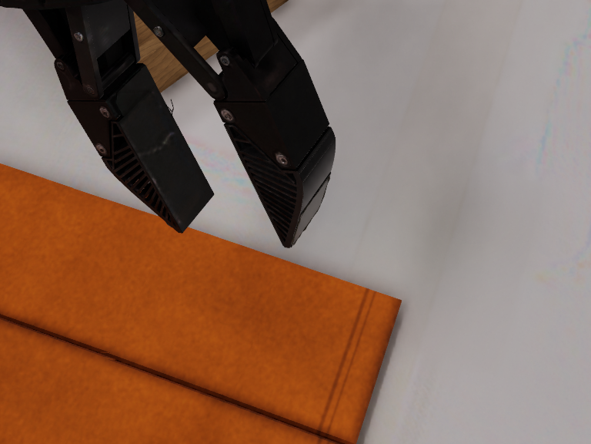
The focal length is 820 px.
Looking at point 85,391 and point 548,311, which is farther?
point 548,311

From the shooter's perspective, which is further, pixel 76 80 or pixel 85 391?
pixel 85 391

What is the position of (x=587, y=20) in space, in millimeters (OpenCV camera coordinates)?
(192, -132, 537)

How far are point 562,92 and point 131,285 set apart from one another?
0.948 feet

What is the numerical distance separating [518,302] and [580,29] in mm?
202

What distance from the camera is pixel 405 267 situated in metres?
0.45

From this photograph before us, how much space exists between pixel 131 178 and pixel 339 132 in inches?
7.01

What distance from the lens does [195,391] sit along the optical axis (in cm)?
40.4

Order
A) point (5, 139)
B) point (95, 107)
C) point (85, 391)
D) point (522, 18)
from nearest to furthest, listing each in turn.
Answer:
point (95, 107) → point (85, 391) → point (5, 139) → point (522, 18)

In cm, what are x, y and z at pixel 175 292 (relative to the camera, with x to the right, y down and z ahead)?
(-6.3, 3.7, 42.9)

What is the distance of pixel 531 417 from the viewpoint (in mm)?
415

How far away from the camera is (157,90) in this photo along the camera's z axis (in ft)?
1.10

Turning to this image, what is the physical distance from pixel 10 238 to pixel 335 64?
0.725ft

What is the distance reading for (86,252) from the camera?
0.44 meters

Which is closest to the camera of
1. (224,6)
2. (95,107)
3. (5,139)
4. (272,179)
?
(224,6)

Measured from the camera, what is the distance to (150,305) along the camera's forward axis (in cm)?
42.6

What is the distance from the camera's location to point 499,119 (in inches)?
19.64

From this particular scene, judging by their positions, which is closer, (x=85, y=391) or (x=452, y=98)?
(x=85, y=391)

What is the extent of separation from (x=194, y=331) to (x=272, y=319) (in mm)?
41

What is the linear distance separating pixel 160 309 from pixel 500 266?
18.8 centimetres

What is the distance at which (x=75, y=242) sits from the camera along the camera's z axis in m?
0.44

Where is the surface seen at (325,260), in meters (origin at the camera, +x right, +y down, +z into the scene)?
(0.017, 0.021, 0.451)

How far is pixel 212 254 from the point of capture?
44.0cm
